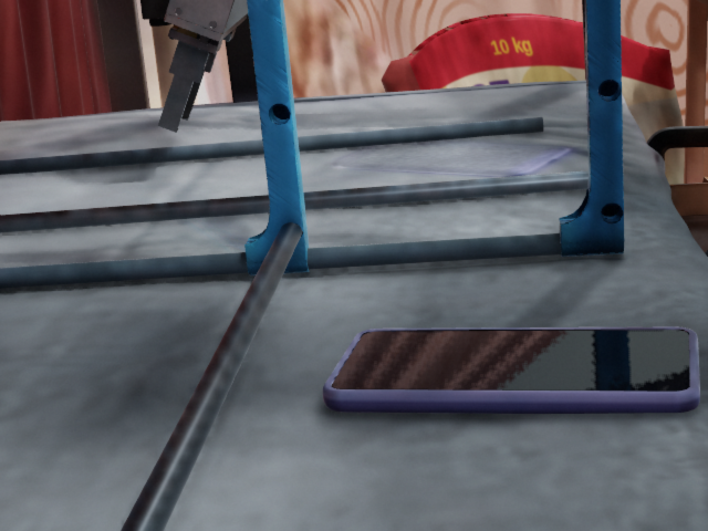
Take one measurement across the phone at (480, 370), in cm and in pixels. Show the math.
True span ≈ 15.9 cm
Edge pixels: (331, 371), (698, 369)
Span in pixels = sqrt((698 - 331)^2 + (371 - 369)^2) = 367 px
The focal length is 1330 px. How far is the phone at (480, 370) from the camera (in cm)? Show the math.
Depth = focal length * true span / span in pixels = 1330 * 15.9 / 367 = 57.6 cm
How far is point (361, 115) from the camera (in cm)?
122.5
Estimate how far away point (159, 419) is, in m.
0.587
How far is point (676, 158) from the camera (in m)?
2.159
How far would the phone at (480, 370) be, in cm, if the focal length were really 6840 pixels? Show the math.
Depth = focal length * true span / span in pixels = 6840 * 15.9 / 367 = 296.3 cm
